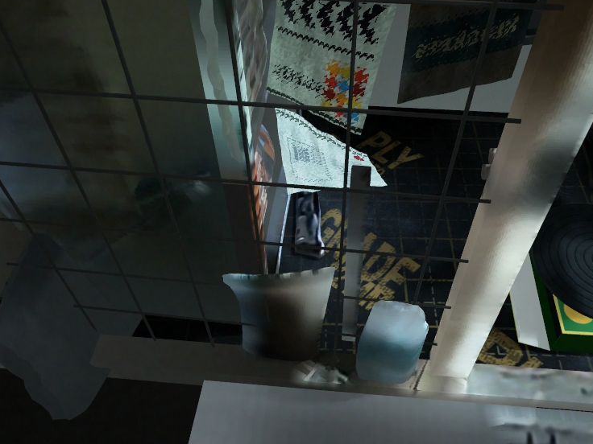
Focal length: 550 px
What depth does the camera see point x=174, y=74 at in cm? Reply in plain English. Approximately 29.4 cm.
How far off is point x=77, y=154 from whoever took this picture in cm? Reply in plain English. Roughly 35.2 cm from the viewpoint.
Which is closer to where the photo was taken from, point x=95, y=265 or point x=332, y=84? Reply in plain English. The closer one is point x=332, y=84.
So how far away from us is point x=304, y=19 in this picture in cm? Reply in plain English. That's 27.1 cm.
